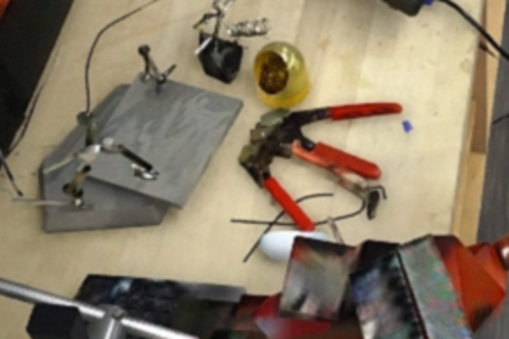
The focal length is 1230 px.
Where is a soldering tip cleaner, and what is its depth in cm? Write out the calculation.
Position in the image: (289, 69)
Endpoints: (282, 41), (282, 107)
Apparent size = 107 - 41 = 66 px
Real size ≈ 8.2 cm
Depth = focal length × real size / apparent size = 1230 × 8.2 / 66 = 152.8 cm
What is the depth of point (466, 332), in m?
1.123
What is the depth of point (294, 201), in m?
1.391
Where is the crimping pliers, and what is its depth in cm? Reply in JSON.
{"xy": [251, 156], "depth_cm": 143.5}
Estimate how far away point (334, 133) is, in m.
1.462
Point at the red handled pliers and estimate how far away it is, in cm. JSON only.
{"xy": [362, 168], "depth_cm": 141.3}
